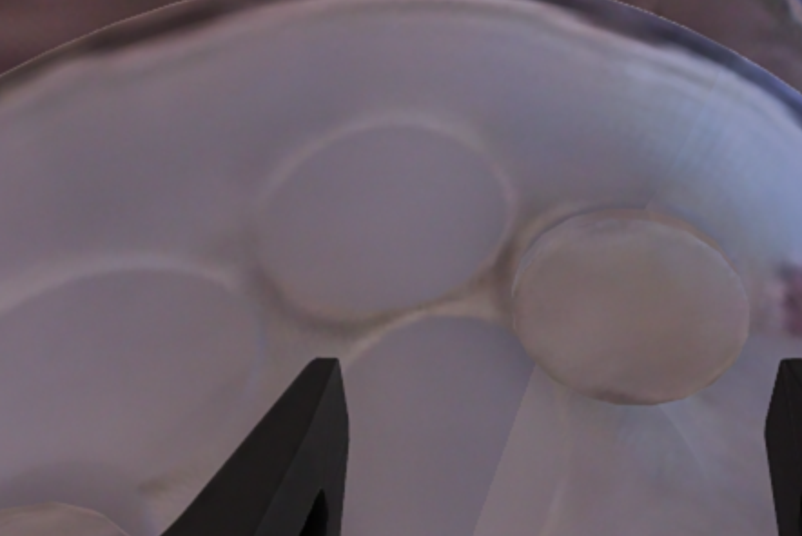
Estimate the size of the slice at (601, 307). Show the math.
Physical size ≈ 4.1 cm
Endpoints: (511, 307), (749, 307)
Size in pixels = 749 - 511 = 238 px
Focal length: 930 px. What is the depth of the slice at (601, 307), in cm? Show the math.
Distance from the camera = focal length × physical size / size in pixels = 930 × 4.1 / 238 = 16.0 cm
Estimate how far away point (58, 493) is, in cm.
13.9
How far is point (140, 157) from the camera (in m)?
0.126
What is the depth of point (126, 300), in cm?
13.3
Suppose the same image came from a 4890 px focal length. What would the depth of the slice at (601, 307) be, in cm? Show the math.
Distance from the camera = focal length × physical size / size in pixels = 4890 × 4.1 / 238 = 84.2 cm
